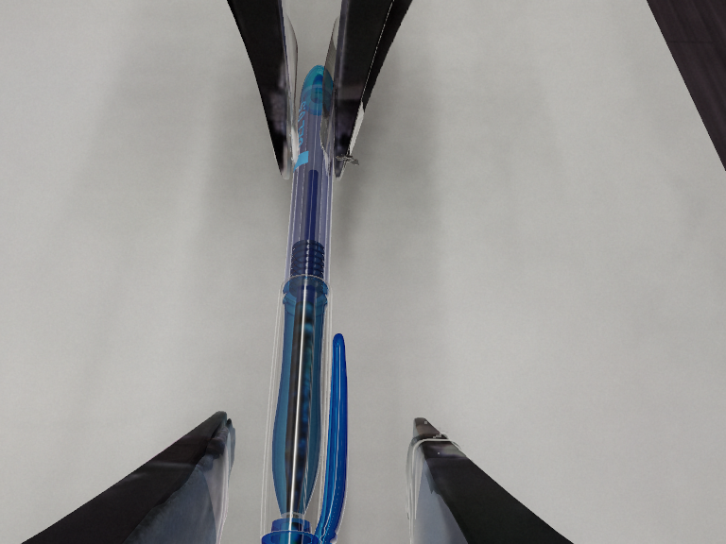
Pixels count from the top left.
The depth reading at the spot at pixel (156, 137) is 25.7 centimetres.
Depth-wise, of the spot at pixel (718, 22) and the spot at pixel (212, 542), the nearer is the spot at pixel (212, 542).
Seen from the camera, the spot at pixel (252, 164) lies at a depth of 24.9 centimetres.
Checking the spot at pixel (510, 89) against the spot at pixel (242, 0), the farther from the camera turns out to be the spot at pixel (510, 89).
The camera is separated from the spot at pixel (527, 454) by 18.4 centimetres.
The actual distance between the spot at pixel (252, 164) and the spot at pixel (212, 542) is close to 17.1 centimetres.
